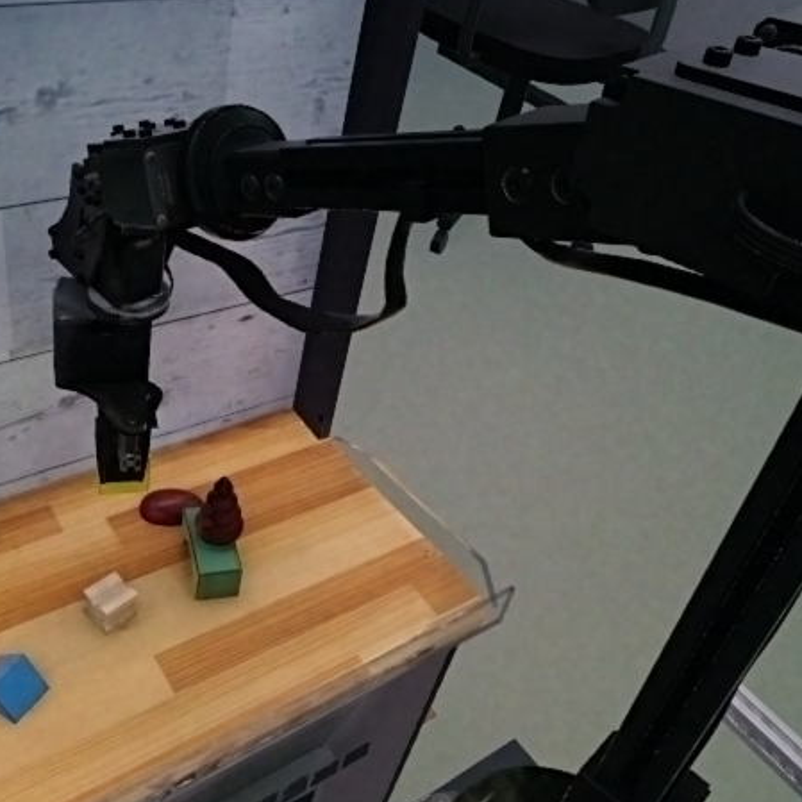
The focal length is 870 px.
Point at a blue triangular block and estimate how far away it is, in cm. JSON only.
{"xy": [16, 679], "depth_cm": 50.3}
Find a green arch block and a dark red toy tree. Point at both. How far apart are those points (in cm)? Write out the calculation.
Green arch block: at (211, 574), depth ~ 56.1 cm
Dark red toy tree: at (222, 518), depth ~ 56.4 cm
Difference in the image plane ~ 3.6 cm
Depth difference = 56.4 - 56.1 = 0.3 cm
Total distance = sqrt(difference in the image plane**2 + depth difference**2) = sqrt(3.6**2 + 0.3**2) = 3.6 cm
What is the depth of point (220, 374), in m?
0.667
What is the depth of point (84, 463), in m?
0.648
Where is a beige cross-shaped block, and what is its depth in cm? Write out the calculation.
Pixel: (102, 602)
Edge pixels: (88, 617), (132, 588)
Apparent size = sqrt((132 - 88)**2 + (617 - 588)**2) = 53 px
True size ~ 3.4 cm
Distance from the camera = focal length * true size / apparent size = 870 * 3.4 / 53 = 55.8 cm
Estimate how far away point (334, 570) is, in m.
0.613
